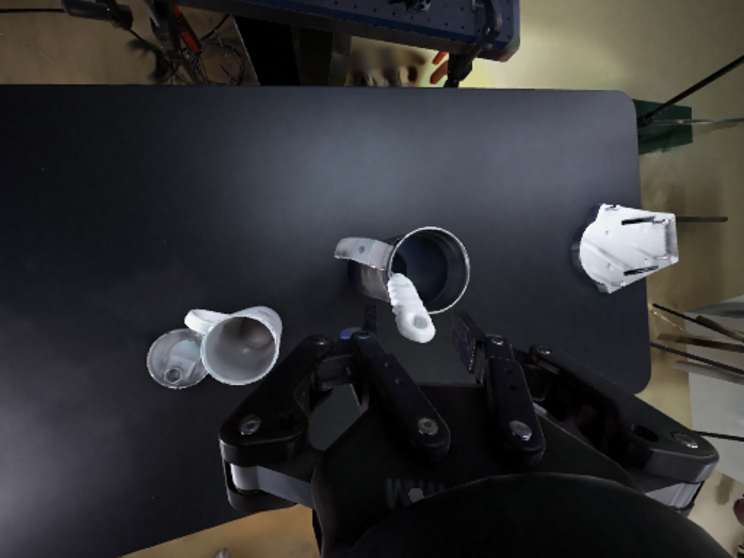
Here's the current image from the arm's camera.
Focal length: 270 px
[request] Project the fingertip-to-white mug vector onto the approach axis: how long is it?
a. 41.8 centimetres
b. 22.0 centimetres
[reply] b. 22.0 centimetres
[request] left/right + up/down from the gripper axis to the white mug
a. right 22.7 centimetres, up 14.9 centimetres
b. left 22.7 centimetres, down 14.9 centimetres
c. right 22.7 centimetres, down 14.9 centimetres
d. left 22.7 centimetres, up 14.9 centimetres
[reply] b. left 22.7 centimetres, down 14.9 centimetres
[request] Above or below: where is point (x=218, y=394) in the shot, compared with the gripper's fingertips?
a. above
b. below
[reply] b. below
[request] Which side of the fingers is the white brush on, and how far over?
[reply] left 0.5 centimetres
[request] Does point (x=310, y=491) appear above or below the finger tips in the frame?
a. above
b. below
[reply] b. below
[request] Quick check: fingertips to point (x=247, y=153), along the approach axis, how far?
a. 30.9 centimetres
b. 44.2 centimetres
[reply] a. 30.9 centimetres
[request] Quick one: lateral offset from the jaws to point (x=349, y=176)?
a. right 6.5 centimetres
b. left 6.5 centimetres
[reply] b. left 6.5 centimetres
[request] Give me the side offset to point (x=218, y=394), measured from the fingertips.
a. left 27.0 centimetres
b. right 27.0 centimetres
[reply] a. left 27.0 centimetres
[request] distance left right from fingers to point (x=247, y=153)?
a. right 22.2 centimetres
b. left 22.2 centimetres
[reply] b. left 22.2 centimetres
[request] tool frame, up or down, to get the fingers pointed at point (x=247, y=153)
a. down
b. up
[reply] b. up
